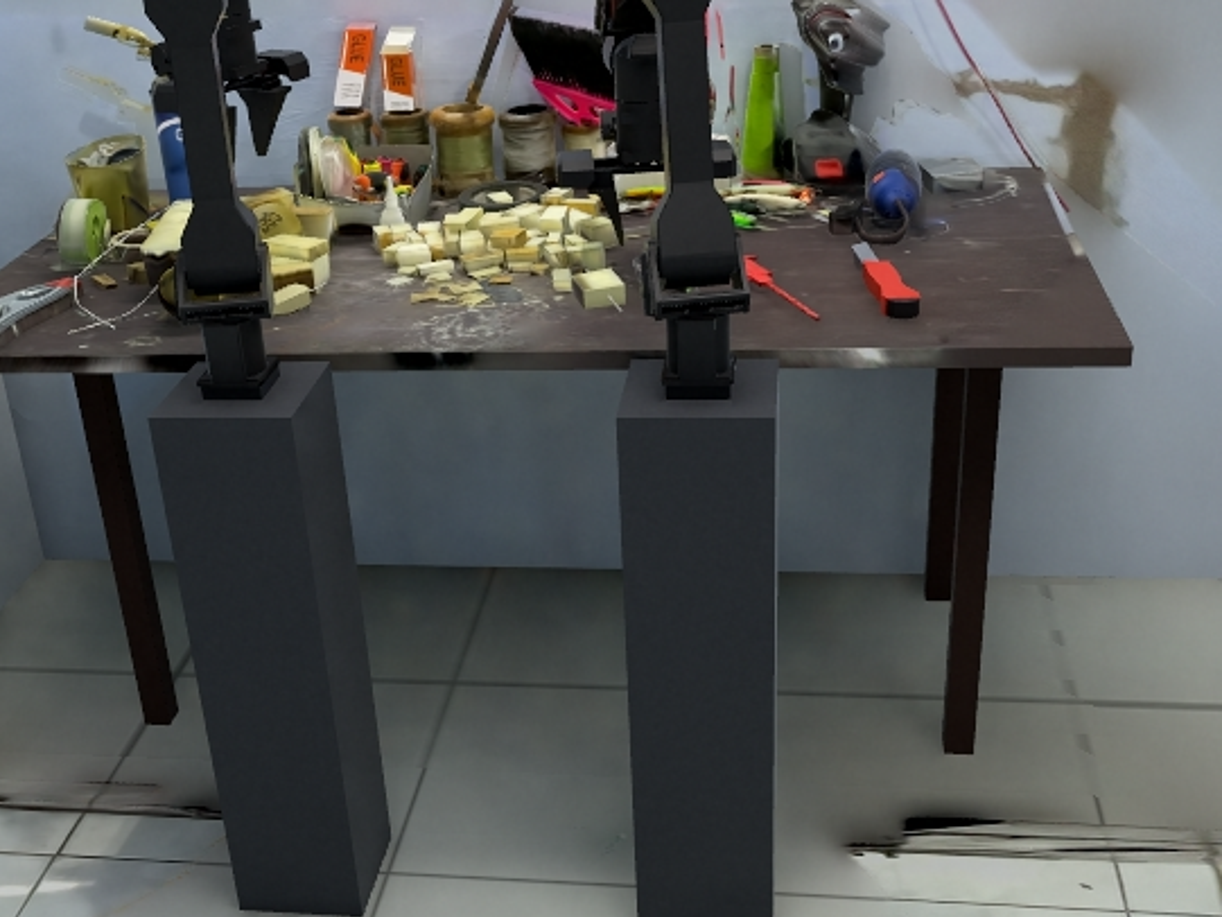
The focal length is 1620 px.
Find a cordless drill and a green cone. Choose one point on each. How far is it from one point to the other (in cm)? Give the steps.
Cordless drill: at (841, 145), depth ~ 198.0 cm
Green cone: at (762, 95), depth ~ 201.5 cm
Difference in the image plane ~ 11.5 cm
Depth difference = 201.5 - 198.0 = 3.5 cm
Straight-line distance = sqrt(difference in the image plane**2 + depth difference**2) = sqrt(11.5**2 + 3.5**2) = 12.0 cm
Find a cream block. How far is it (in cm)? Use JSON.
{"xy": [606, 285], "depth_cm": 168.8}
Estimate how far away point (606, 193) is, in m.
1.69
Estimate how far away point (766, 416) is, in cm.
141.6
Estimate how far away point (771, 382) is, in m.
1.48
